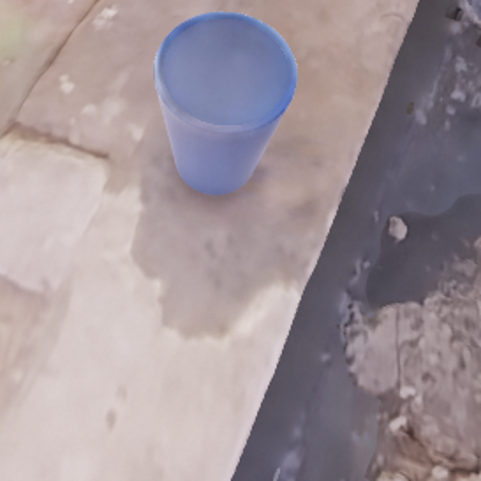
Operator: With the gripper opened to 100 millimetres, will the blue tumbler at (x=251, y=81) fit between the fingers? True or false?
Robot: True
Operator: depth of the blue tumbler at (x=251, y=81)
Measure in mm. Leave out the unit.
Robot: 276
Operator: Please tell me how long the blue tumbler at (x=251, y=81) is. Measure in mm. Leave out the unit.
Robot: 103
